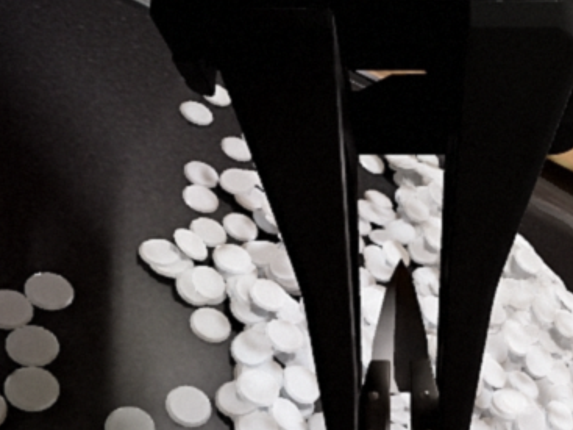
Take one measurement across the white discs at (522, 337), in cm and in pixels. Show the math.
Actual span ≈ 3.1 cm
Opposite edges: (513, 314), (538, 378)
Span in the image = √((538 - 513)² + (378 - 314)²) = 69 px
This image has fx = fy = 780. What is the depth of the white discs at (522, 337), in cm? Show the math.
Depth = focal length · actual span / span in the image = 780 · 3.1 / 69 = 35.0 cm
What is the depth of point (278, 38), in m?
0.122
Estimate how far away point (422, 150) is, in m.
0.186
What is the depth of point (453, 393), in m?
0.129
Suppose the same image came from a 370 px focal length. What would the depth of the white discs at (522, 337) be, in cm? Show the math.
Depth = focal length · actual span / span in the image = 370 · 3.1 / 69 = 16.6 cm
